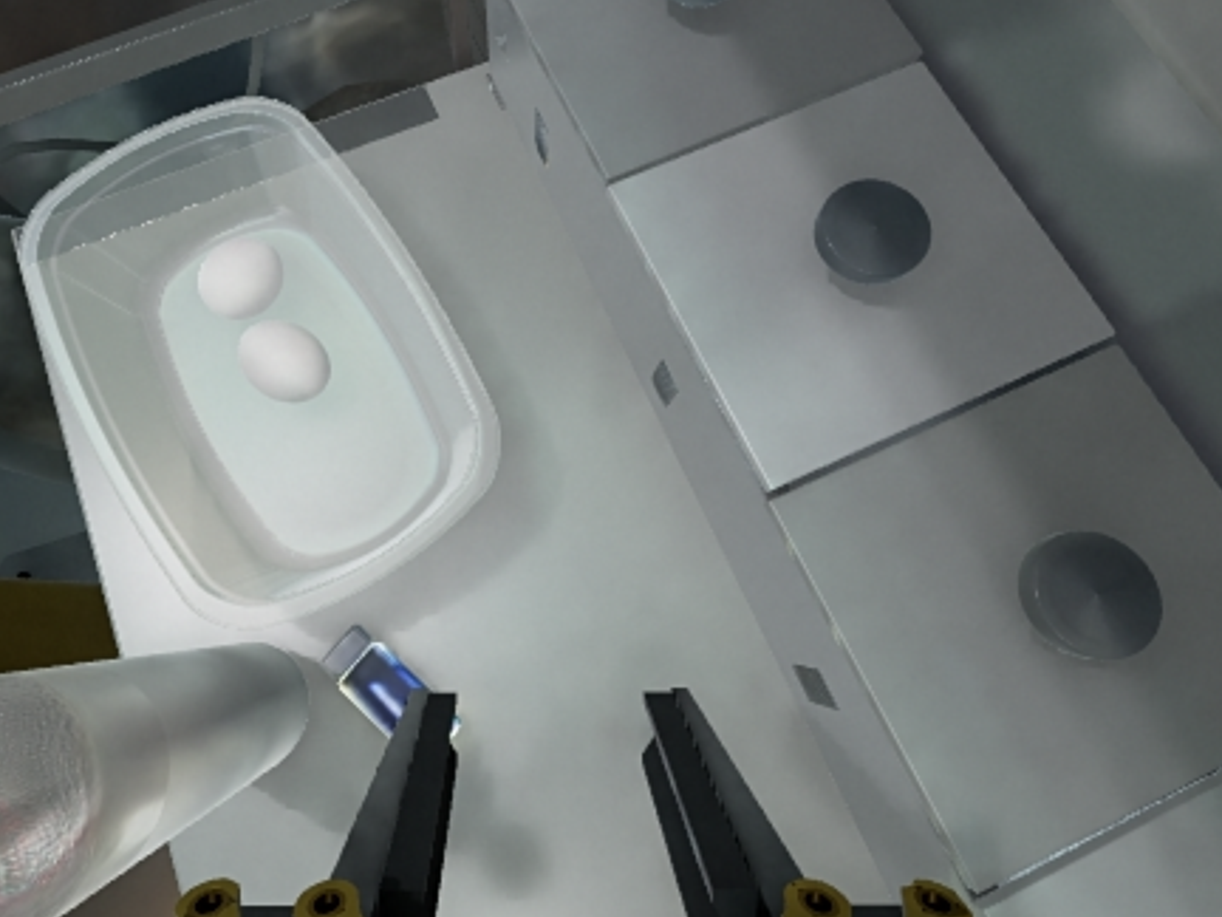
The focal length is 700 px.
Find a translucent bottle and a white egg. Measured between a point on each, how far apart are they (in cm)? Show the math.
Translucent bottle: at (43, 793), depth: about 16.0 cm
White egg: at (239, 287), depth: about 38.1 cm
Gap across the image: about 15.9 cm
Depth gap = 38.1 - 16.0 = 22.1 cm
Straight-line distance = sqrt(gap across the image^2 + depth gap^2) = sqrt(15.9^2 + 22.1^2) = 27.2 cm
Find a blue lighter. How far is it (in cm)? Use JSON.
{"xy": [371, 675], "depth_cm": 35.4}
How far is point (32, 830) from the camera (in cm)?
15.7
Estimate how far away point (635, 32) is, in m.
0.351
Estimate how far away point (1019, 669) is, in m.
0.270
